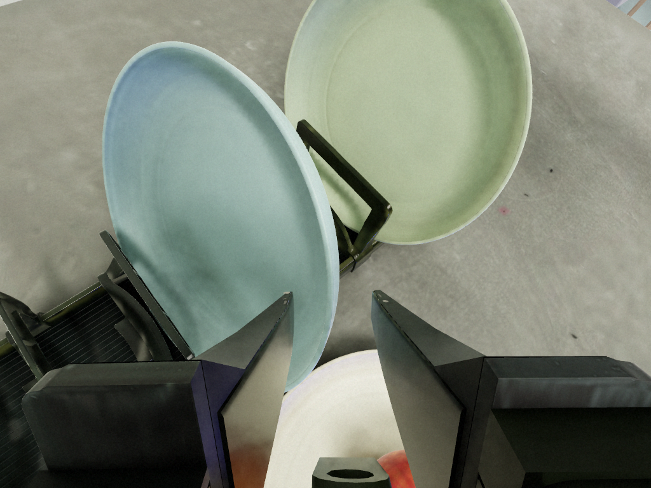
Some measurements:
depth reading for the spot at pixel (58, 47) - 38.2 centimetres
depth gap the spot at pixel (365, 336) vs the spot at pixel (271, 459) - 5.2 centimetres
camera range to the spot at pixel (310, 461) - 25.0 centimetres
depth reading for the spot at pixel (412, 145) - 27.4 centimetres
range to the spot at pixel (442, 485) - 7.7 centimetres
